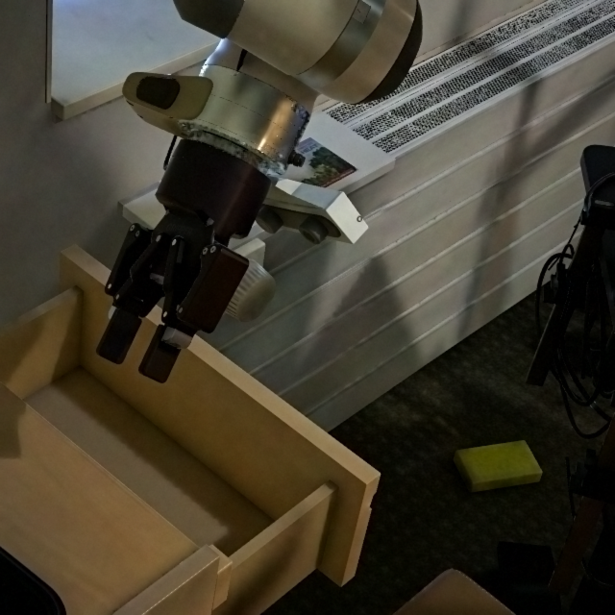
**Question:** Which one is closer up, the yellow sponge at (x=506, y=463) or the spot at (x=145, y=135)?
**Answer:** the spot at (x=145, y=135)

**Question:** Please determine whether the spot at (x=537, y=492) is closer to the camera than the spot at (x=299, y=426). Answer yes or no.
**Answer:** no

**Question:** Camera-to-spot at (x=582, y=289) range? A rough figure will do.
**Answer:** approx. 1.5 meters

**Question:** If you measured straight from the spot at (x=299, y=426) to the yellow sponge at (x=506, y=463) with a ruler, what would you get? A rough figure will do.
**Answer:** approx. 1.0 meters

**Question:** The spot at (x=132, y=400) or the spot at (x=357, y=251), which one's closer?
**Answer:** the spot at (x=132, y=400)

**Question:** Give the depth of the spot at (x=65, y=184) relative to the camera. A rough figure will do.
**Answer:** approx. 1.5 meters

